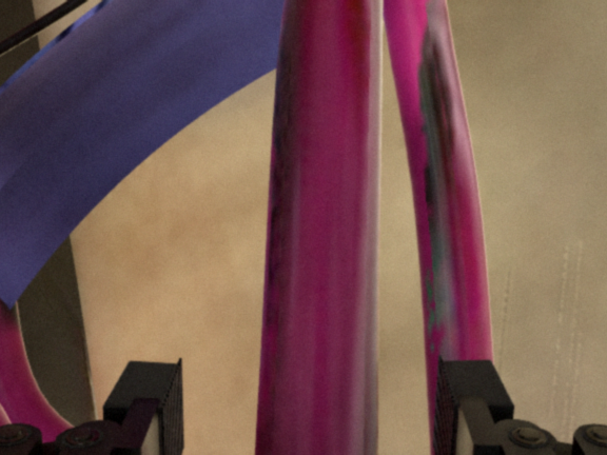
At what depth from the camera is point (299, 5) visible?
15.2 cm

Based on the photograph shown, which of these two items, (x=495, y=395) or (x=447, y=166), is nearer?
(x=495, y=395)

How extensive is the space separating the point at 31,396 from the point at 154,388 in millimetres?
157

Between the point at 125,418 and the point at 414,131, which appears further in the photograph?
the point at 414,131

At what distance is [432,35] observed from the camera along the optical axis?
0.237m

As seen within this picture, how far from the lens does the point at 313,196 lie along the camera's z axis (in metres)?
0.132

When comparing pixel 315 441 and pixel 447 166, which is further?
pixel 447 166

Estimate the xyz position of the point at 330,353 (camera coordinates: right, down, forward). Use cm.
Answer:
(0.4, 1.8, 12.4)

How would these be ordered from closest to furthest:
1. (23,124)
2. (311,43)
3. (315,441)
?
(315,441) → (311,43) → (23,124)

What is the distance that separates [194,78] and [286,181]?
0.139 m

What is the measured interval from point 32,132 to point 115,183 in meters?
0.031

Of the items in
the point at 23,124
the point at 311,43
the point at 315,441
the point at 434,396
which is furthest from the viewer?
the point at 23,124

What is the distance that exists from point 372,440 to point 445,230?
114 millimetres

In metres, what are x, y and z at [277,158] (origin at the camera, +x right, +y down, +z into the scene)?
(-0.004, -0.011, 0.140)

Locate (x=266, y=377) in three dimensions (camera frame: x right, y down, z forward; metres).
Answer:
(-0.006, 0.022, 0.128)

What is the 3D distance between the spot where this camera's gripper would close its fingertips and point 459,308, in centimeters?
9.0

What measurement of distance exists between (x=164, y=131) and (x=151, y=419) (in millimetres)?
162

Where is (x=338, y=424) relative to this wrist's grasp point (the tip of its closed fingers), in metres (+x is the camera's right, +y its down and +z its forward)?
(0.004, -0.001, -0.025)

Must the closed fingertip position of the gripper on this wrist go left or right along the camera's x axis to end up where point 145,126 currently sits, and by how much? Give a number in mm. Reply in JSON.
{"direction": "left", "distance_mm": 51}

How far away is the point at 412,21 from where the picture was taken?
23.7 cm

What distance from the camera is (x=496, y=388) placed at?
0.428 ft

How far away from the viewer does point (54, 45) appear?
22.5 cm

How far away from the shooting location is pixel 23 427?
0.120 m

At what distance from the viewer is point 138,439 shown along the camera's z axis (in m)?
0.117

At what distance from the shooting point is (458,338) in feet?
0.736

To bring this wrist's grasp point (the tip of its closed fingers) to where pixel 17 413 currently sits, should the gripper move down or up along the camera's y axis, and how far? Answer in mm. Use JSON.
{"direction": "down", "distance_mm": 29}

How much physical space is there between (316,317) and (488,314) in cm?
11.6
